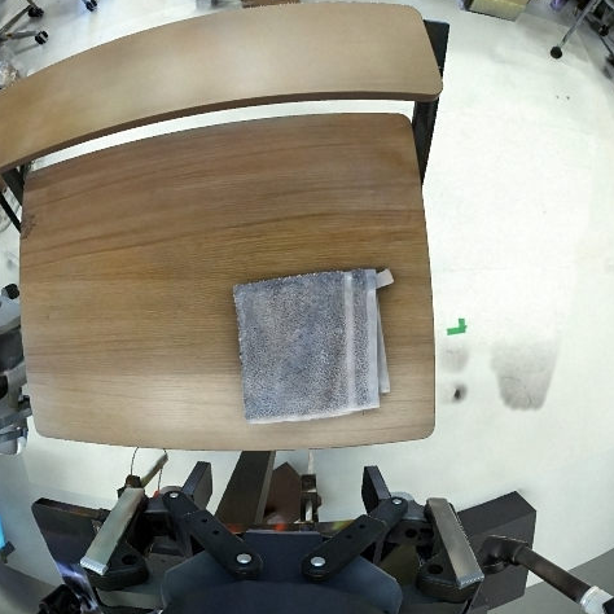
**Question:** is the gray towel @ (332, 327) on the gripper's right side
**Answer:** yes

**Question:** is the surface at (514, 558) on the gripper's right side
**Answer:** yes

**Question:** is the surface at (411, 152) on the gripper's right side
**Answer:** yes

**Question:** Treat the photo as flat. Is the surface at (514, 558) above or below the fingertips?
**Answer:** below

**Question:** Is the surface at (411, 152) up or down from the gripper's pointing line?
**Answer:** up

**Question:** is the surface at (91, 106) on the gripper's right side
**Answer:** no

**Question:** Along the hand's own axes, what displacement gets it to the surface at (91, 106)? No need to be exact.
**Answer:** 23 cm left, 33 cm up and 13 cm forward

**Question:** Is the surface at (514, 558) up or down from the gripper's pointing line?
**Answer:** down

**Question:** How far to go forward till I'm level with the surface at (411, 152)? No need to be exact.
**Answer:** 24 cm

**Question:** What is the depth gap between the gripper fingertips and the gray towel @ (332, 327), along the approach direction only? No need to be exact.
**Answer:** 21 cm

